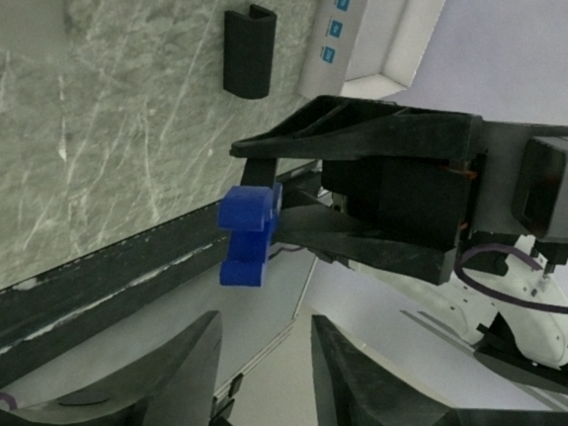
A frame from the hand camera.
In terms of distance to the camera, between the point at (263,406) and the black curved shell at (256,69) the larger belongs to the point at (263,406).
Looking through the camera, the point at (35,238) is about fourteen inches away.
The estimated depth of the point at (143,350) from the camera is twenty-three inches.
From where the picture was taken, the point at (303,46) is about twenty-one inches away.
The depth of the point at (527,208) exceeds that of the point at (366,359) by five inches.
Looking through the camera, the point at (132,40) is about thirteen inches away.
